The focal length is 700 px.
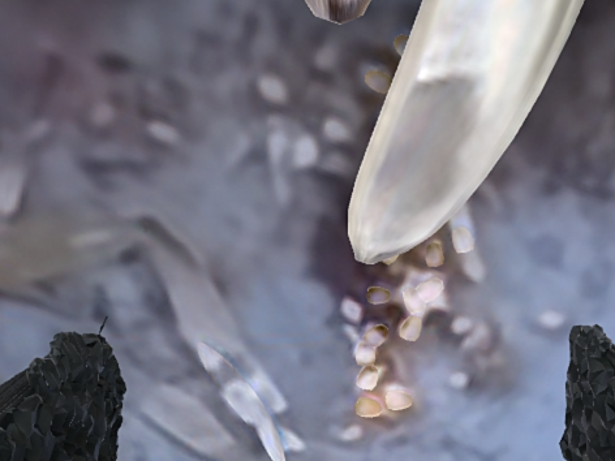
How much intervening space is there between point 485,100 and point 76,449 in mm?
138

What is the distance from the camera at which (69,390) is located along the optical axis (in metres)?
0.089

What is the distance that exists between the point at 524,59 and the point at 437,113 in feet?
0.089

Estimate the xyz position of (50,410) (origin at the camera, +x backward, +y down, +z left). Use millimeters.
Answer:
(-84, 21, 30)

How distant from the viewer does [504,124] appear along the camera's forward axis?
0.633ft

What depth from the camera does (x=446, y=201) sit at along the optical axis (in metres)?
0.207

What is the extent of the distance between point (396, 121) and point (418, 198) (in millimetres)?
24

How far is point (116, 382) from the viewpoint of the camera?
105 mm

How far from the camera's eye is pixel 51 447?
0.275ft

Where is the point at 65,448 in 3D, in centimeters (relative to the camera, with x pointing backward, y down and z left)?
(-9.0, 2.7, 3.0)

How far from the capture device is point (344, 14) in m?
0.200

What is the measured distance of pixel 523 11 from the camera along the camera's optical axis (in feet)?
0.581

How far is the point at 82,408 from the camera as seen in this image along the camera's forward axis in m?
0.092

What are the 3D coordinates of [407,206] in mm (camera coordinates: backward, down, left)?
(-208, -7, -30)

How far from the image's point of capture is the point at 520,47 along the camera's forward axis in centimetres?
18.2
